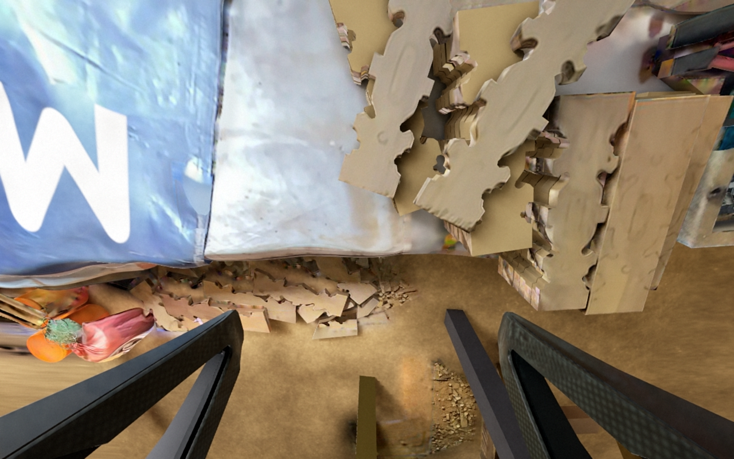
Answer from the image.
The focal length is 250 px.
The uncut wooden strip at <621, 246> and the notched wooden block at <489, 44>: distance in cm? 25.4 centimetres
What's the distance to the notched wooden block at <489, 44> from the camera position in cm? 21.9 centimetres
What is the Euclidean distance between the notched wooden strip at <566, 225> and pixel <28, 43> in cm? 64.1 centimetres
